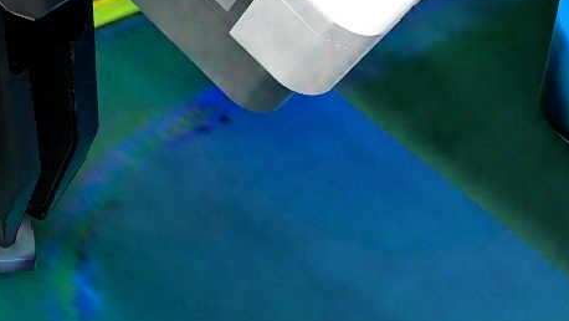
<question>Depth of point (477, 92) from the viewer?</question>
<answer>0.328 m.</answer>
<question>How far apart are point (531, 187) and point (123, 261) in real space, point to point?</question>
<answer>0.126 m.</answer>
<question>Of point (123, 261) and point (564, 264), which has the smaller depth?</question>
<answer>Point (123, 261).</answer>
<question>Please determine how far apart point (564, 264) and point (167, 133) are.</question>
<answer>0.114 m.</answer>
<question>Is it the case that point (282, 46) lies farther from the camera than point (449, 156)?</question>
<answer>No.</answer>
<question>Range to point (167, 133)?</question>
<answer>0.275 m.</answer>
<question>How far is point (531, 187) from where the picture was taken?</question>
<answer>0.299 m.</answer>
